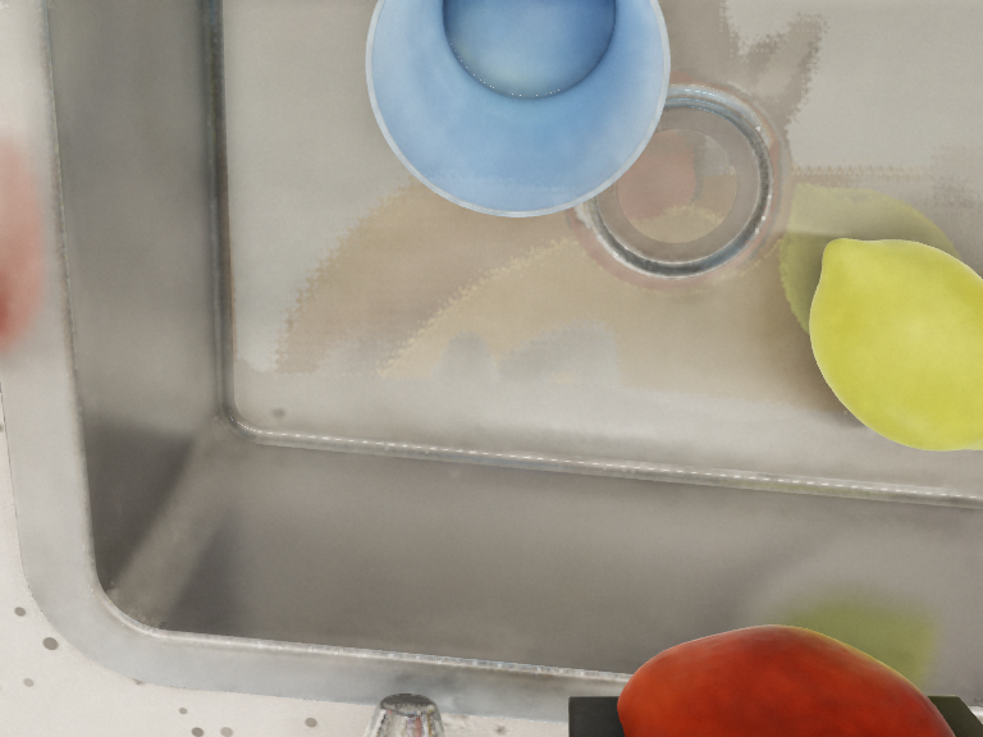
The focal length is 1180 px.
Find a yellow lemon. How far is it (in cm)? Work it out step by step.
Position in the image: (887, 319)
Opposite edges: (895, 239), (895, 442)
Size in pixels = 442 − 239 = 203 px
Actual size ≈ 4.3 cm
Distance from the camera = focal length × actual size ÷ size in pixels = 1180 × 4.3 ÷ 203 = 25.0 cm
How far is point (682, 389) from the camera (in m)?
0.281
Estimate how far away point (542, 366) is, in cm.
28.1
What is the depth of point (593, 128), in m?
0.219
